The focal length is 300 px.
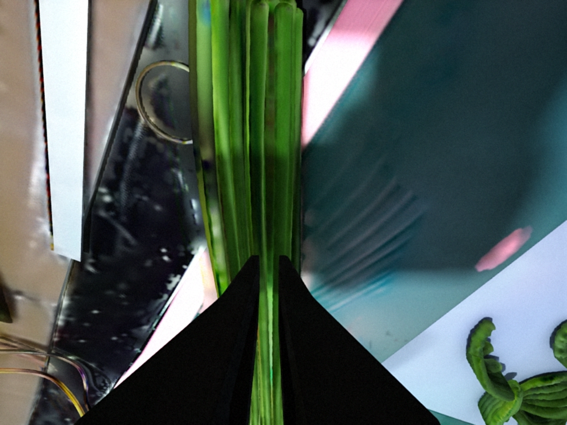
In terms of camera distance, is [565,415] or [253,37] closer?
[253,37]

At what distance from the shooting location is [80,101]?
0.112 meters

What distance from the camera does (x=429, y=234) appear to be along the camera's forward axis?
153mm

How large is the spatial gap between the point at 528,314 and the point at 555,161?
104mm

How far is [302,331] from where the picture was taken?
64 millimetres

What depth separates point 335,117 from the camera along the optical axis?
0.121 metres

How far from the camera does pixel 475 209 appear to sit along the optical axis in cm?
14.5

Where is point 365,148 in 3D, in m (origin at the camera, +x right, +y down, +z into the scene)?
(0.034, -0.027, 0.128)

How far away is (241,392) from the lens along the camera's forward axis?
3.50 inches

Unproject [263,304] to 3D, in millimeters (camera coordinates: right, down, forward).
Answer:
(-11, 48, 158)

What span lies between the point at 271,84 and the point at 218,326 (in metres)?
0.079

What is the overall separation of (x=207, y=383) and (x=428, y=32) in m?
0.124

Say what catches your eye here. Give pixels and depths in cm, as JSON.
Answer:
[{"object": "wires", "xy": [41, 373], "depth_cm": 18.7}, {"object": "flat white strip", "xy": [64, 136], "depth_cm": 11.9}, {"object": "long green rod", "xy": [281, 215], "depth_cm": 12.7}]

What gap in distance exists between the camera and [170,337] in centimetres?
19.4

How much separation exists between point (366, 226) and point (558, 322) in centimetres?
15.1

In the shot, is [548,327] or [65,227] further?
[548,327]

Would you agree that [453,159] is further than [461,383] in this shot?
No

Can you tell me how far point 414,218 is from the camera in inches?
5.81
